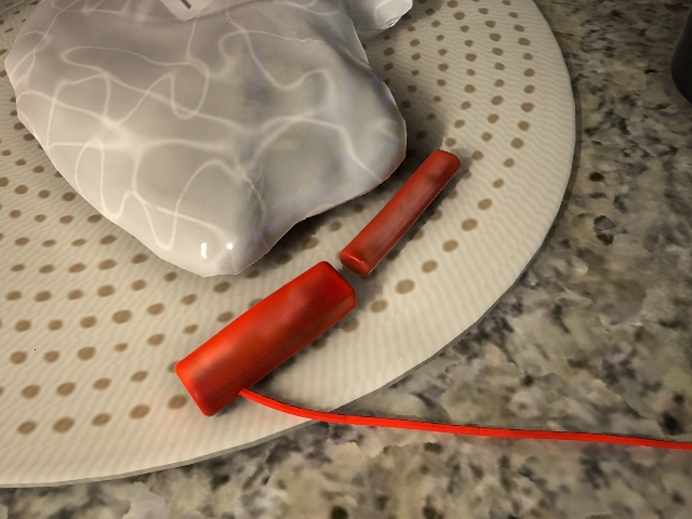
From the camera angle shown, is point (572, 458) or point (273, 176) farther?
point (273, 176)

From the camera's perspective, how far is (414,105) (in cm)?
27.6

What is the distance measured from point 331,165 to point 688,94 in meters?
0.16

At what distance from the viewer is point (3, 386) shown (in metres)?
0.20

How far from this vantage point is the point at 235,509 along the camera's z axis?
177mm

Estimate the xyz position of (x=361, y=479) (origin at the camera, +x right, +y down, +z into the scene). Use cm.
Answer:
(0.5, 6.5, 17.9)

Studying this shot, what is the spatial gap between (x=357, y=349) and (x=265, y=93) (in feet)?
0.35

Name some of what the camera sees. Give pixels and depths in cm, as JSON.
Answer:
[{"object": "red cylinder", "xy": [332, 292], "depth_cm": 20.0}, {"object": "red rod", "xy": [417, 193], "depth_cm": 23.0}]

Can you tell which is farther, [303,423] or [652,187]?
[652,187]

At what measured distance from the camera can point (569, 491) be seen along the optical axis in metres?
0.17

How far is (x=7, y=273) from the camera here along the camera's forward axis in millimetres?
234

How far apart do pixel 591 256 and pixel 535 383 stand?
0.06 metres

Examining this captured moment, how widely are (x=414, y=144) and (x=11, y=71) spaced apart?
200 mm

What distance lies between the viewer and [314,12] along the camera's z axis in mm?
272

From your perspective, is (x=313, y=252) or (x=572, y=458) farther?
(x=313, y=252)

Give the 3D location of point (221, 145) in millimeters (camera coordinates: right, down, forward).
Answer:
(-46, -42, 223)

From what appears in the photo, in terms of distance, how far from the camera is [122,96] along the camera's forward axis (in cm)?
24.7

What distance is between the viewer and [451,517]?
17.1cm
